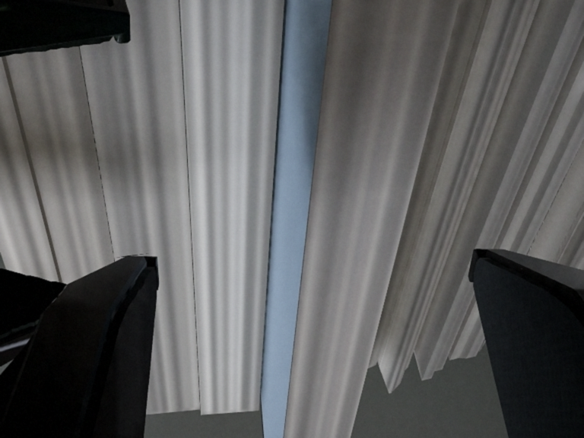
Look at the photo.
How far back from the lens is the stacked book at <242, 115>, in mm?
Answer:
153
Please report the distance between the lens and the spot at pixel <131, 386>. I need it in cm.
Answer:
8.3
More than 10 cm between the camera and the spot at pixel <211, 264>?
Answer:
yes
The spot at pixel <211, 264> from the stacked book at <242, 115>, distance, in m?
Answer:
0.049
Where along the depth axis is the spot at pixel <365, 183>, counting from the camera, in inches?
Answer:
4.3
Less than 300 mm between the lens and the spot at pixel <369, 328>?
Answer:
yes
